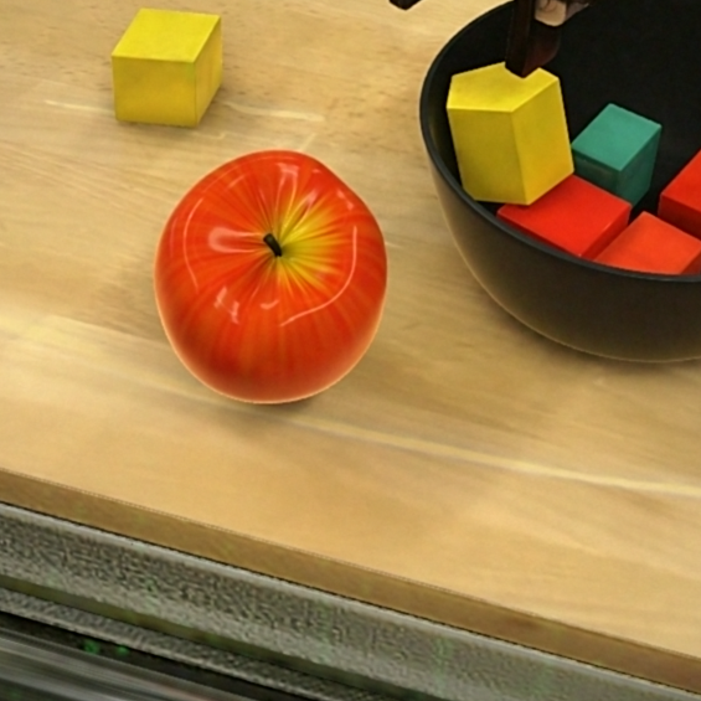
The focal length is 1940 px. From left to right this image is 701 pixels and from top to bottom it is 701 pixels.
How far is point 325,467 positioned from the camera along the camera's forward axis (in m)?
0.664

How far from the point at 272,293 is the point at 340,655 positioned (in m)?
0.133

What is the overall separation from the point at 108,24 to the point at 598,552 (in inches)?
13.37

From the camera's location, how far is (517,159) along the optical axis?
0.696m

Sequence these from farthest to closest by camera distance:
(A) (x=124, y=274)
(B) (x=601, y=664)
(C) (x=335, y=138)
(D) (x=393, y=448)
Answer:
(C) (x=335, y=138) → (A) (x=124, y=274) → (D) (x=393, y=448) → (B) (x=601, y=664)

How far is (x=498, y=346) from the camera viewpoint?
0.707 meters

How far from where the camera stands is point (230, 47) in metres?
0.827

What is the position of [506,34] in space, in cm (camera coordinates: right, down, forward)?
(6.0, -12.2, 75.0)

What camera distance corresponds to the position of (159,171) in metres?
0.770

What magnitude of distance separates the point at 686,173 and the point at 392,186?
11.6 centimetres

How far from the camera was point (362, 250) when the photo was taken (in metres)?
0.628

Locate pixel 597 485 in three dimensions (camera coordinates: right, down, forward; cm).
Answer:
(8.4, 4.6, 66.2)

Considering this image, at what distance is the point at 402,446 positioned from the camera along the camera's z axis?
2.206 feet

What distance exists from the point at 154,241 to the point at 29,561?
13.3 centimetres

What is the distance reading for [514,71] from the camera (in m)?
0.669

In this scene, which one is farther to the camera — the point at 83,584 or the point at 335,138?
the point at 335,138

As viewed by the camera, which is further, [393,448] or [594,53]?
[594,53]
